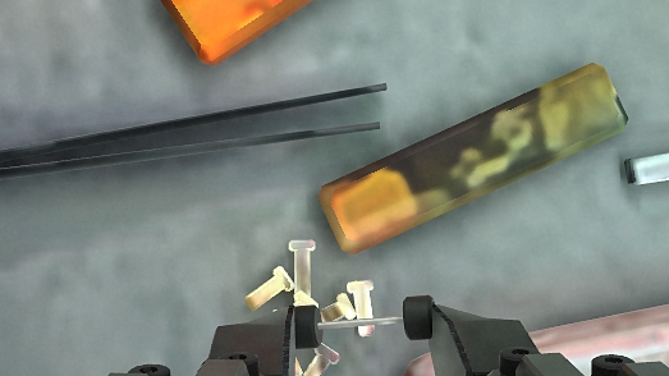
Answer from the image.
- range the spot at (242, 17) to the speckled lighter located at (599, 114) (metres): 0.087
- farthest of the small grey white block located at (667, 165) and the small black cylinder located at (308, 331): small grey white block
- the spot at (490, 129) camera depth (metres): 0.268
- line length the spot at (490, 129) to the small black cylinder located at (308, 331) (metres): 0.072
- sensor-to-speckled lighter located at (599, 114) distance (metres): 0.268
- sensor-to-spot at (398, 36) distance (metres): 0.278
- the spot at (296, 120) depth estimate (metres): 0.278
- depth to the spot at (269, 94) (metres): 0.278
